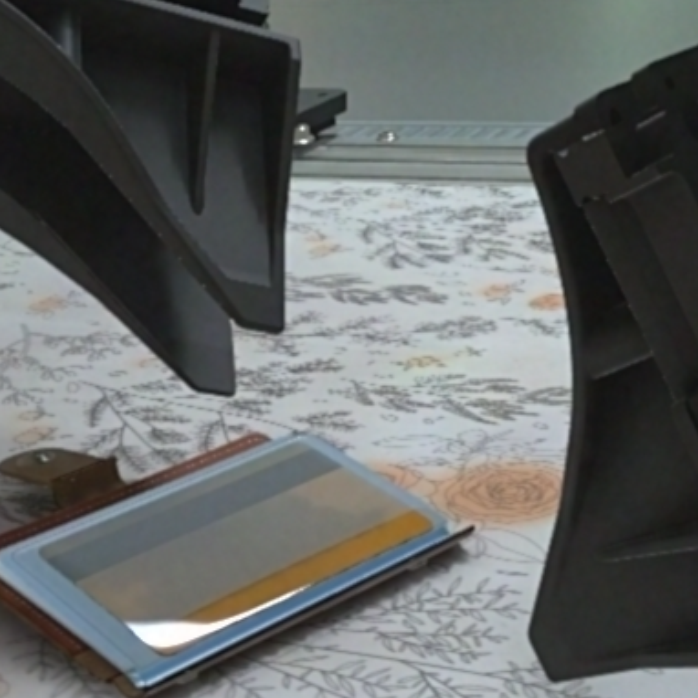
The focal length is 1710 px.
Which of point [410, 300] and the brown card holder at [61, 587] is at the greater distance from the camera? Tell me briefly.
Comparing the brown card holder at [61, 587] and point [410, 300], the more distant object is point [410, 300].
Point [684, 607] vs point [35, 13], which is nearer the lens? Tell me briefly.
Between point [684, 607] and point [35, 13], the one more in the foreground is point [684, 607].
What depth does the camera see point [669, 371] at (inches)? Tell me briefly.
Point [669, 371] lies at roughly 11.4 inches from the camera.
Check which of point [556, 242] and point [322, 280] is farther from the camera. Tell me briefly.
In this photo, of point [556, 242] and point [322, 280], the more distant one is point [322, 280].
